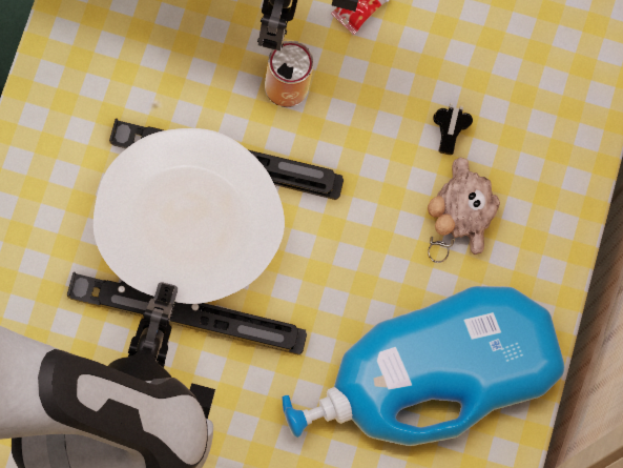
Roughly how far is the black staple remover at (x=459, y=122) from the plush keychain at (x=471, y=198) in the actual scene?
Roughly 0.10 m in a straight line.
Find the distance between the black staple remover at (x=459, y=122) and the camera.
2.12 m from the camera.
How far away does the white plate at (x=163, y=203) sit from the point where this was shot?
The depth is 2.05 m.
